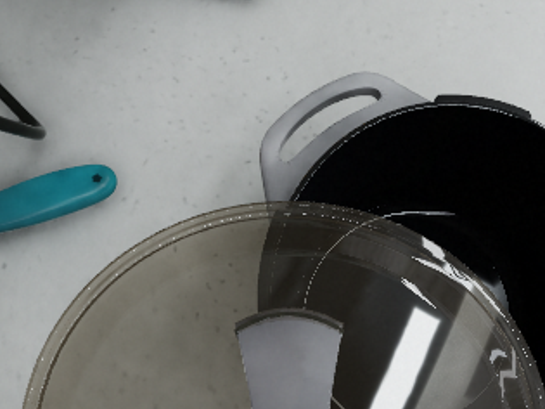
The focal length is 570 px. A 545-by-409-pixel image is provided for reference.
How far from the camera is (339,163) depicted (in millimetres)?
170

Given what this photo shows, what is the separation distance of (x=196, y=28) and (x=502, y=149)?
155mm

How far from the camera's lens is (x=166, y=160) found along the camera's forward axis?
0.795 feet

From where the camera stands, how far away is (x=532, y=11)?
0.871ft

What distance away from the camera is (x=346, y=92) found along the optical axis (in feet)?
0.556

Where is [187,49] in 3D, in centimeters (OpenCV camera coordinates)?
(-4.0, -7.2, 25.8)

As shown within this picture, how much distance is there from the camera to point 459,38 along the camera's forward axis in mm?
260

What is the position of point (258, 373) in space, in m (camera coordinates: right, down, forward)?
(-0.003, 0.030, 0.099)

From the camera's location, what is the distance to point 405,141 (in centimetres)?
18.1

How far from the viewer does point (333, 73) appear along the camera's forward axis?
10.00 inches

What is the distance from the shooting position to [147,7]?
10.46 inches

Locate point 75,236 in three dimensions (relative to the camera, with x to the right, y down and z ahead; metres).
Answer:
(-0.084, 0.014, 0.233)

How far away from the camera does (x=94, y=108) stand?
25.0cm
